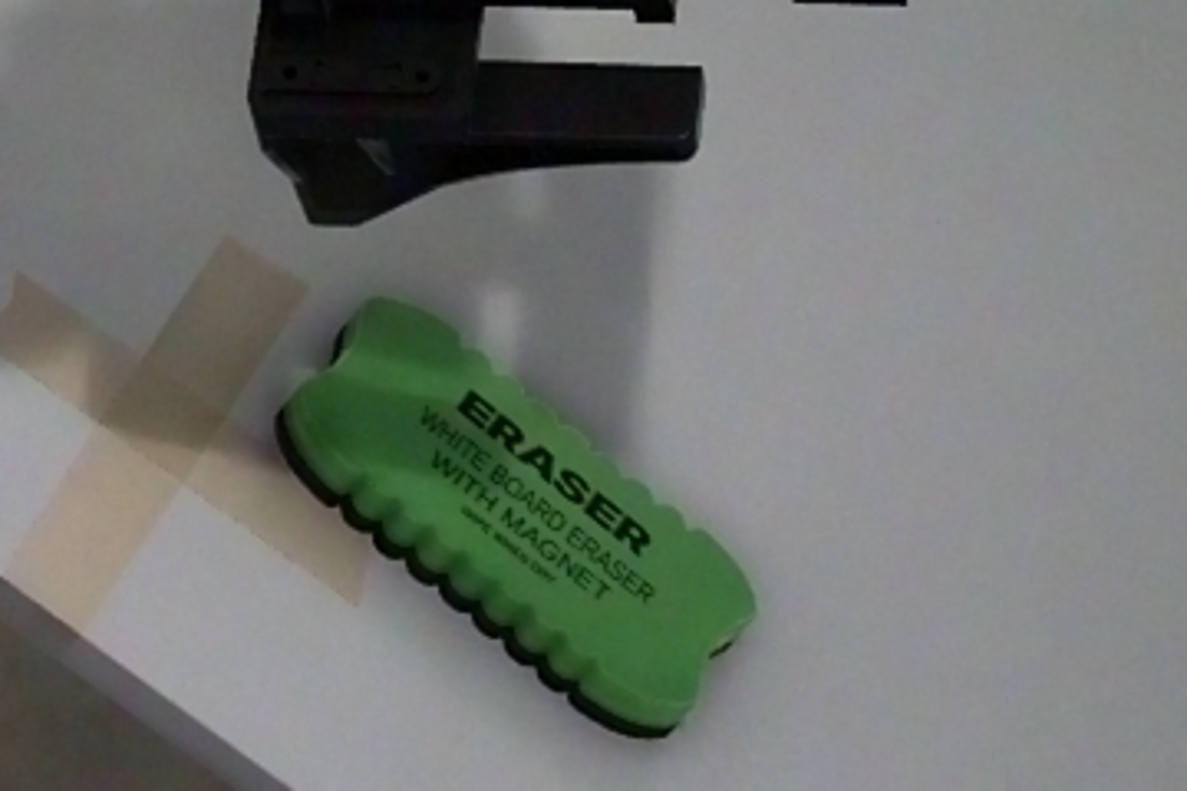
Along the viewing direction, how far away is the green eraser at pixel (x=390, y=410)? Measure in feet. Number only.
6.4
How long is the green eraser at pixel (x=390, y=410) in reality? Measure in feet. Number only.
0.4
